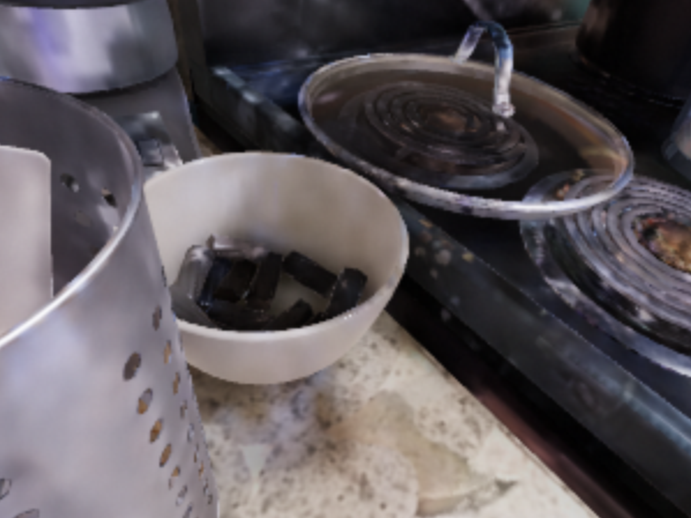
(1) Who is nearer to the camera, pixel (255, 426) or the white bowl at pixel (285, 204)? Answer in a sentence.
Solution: Comparing pixel (255, 426) with the white bowl at pixel (285, 204), the nearer to the camera is pixel (255, 426).
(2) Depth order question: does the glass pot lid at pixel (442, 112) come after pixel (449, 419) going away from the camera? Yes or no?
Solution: yes
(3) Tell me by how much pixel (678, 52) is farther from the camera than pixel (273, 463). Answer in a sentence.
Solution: With pixel (273, 463) set to zero depth, pixel (678, 52) sits at 25.2 cm.
